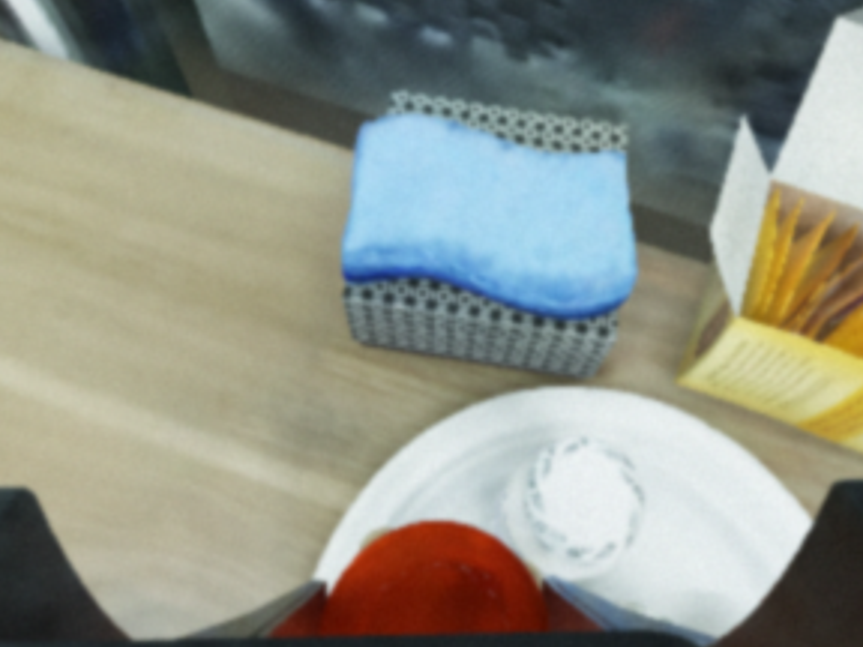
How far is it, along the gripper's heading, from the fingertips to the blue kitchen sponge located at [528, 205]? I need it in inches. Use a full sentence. The forward distance from the fingertips along the gripper's pointing direction to the blue kitchen sponge located at [528, 205] is 6.5 inches.
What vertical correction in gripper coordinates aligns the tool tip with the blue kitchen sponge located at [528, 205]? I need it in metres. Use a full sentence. The up/down offset of the blue kitchen sponge located at [528, 205] from the tool axis, in the gripper's own frame, is 0.015 metres up.
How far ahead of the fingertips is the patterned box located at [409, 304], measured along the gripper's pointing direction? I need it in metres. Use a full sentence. The forward distance from the fingertips along the gripper's pointing direction to the patterned box located at [409, 304] is 0.152 metres.
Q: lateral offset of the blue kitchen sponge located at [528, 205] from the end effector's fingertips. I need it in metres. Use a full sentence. Relative to the jaws, the side-to-side position of the blue kitchen sponge located at [528, 205] is 0.038 metres to the right.
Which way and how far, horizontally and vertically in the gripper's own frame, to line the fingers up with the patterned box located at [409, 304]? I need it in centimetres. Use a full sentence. In the tool frame, pointing the fingers straight at the patterned box located at [409, 304] calls for a shift of 1.0 centimetres to the left and 2.1 centimetres down.
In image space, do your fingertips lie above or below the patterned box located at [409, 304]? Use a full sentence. In the image, the fingertips are below the patterned box located at [409, 304].
